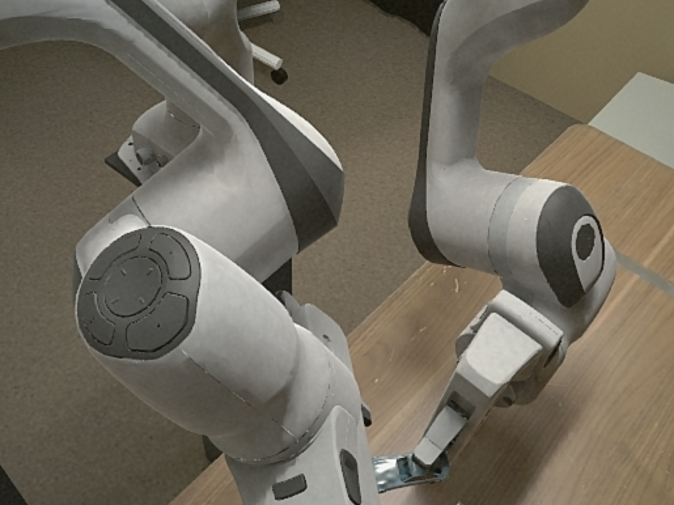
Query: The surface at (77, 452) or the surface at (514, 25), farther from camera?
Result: The surface at (77, 452)
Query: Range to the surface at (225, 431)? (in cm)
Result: 41 cm
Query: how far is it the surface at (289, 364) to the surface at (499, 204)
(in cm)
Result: 32 cm
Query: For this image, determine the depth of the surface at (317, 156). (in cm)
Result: 45 cm
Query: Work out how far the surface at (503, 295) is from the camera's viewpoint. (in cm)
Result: 63 cm
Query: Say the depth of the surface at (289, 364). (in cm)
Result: 41 cm
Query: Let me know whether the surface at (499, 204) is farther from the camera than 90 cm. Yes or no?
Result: No
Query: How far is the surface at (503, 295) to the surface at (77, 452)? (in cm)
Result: 138 cm
